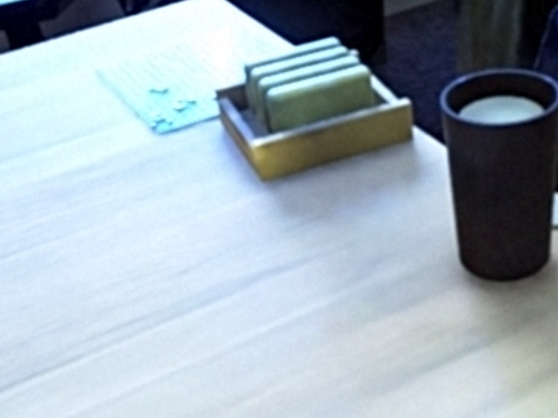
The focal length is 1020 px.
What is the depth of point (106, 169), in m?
0.757
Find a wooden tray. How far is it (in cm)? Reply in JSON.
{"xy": [295, 154], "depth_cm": 71.7}
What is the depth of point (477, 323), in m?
0.577
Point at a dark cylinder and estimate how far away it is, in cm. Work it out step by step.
Position in the image: (491, 199)
Opposite edges: (501, 70), (501, 282)
Size in pixels = 282 - 70 = 212 px
Actual size ~ 12.1 cm
Depth = focal length * actual size / size in pixels = 1020 * 12.1 / 212 = 58.2 cm
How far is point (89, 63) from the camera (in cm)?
91.4
